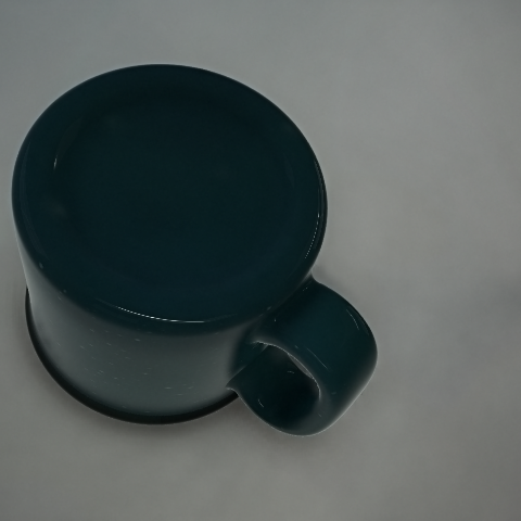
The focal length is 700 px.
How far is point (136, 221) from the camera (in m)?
0.204
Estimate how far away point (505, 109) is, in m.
0.384
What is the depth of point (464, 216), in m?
0.345
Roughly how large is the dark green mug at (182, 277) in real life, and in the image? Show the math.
Real size ≈ 12.9 cm
Opposite edges: (117, 69), (224, 408)
Size in the image = √((224 − 117)² + (408 − 69)²) = 355 px
